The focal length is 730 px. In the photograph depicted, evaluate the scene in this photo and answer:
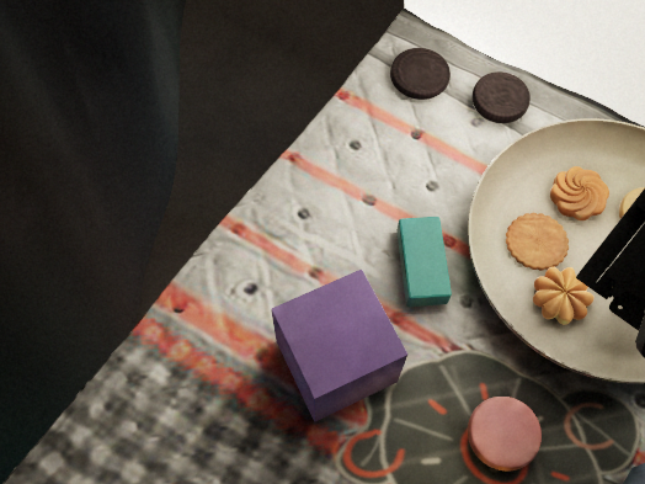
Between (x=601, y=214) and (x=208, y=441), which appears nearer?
(x=208, y=441)

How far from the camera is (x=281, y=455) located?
17.74 inches

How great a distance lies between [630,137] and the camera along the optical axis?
53.5 cm

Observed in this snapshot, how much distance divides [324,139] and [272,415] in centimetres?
20.9

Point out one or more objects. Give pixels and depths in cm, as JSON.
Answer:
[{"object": "pink cookie", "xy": [508, 443], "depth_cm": 44.5}, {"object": "swirl cookie", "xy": [584, 198], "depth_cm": 51.4}, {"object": "flower cookie", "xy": [564, 292], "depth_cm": 48.3}, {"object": "round cookie", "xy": [524, 234], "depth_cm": 51.0}, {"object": "dark cookie", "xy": [495, 106], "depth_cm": 55.3}, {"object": "purple cube", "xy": [353, 329], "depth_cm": 42.3}]

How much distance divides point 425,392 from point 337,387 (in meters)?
0.09

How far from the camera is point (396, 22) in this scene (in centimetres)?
60.1

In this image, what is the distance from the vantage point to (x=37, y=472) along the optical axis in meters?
0.45

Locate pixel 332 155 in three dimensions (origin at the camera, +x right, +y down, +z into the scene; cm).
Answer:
(0.8, -6.4, 54.4)

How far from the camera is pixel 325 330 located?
1.385 ft

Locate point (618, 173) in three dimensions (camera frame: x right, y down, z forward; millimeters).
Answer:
(218, -51, 536)

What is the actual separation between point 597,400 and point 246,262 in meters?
0.25

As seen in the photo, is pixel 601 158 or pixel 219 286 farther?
pixel 601 158

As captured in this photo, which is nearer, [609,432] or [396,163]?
[609,432]

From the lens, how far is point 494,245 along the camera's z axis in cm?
51.0

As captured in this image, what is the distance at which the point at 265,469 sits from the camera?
44.7 cm

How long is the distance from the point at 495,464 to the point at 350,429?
0.09 meters

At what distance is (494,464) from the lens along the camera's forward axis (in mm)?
440
